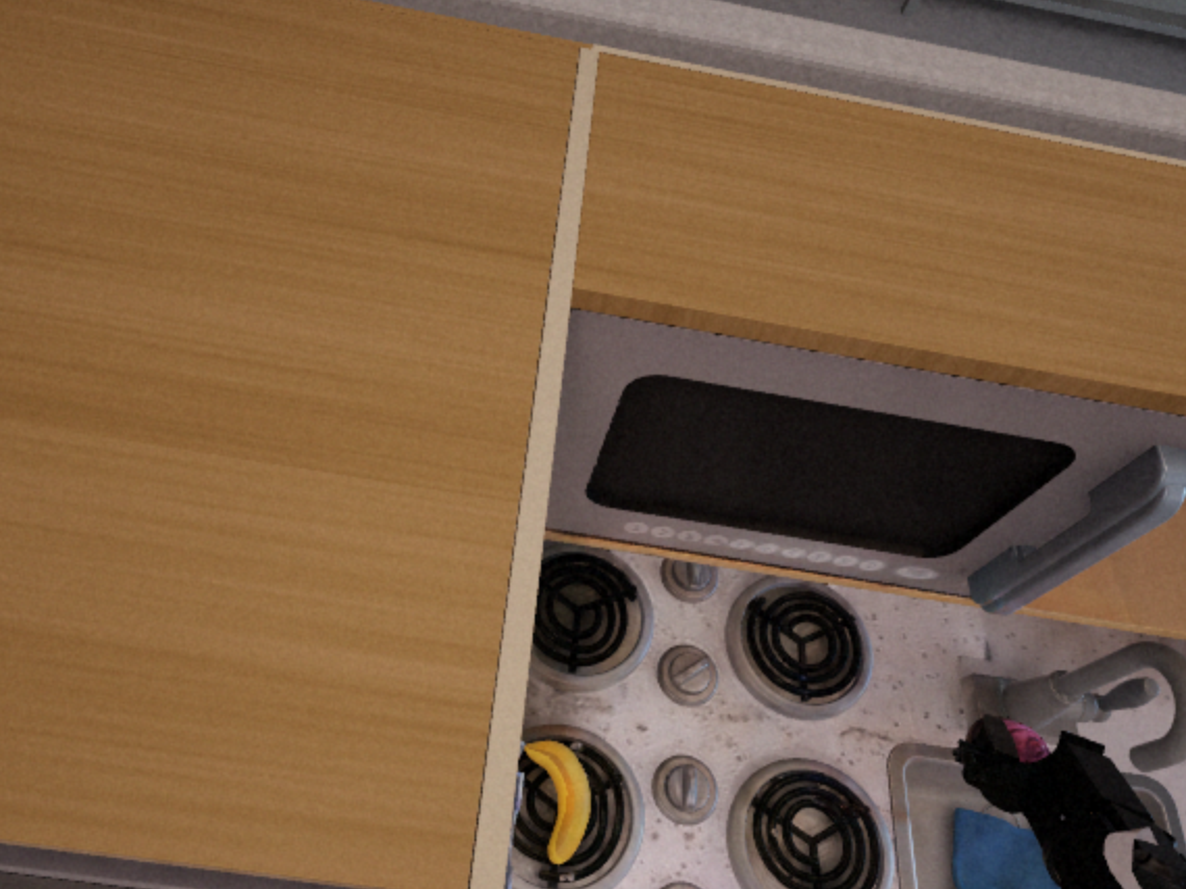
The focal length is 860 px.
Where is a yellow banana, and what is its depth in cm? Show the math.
Pixel: (562, 779)
Edges: (551, 741), (575, 851)
Apparent size = √((575 − 551)² + (851 − 741)²) = 113 px
Actual size ≈ 7.9 cm
Distance = focal length × actual size ÷ apparent size = 860 × 7.9 ÷ 113 = 60.1 cm
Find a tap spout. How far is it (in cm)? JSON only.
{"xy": [1184, 694], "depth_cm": 58.4}
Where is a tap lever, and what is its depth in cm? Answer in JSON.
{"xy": [1110, 702], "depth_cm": 71.5}
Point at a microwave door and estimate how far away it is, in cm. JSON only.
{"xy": [720, 413], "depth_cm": 41.3}
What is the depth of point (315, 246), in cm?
33.0
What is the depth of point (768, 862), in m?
0.656
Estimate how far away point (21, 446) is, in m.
0.272
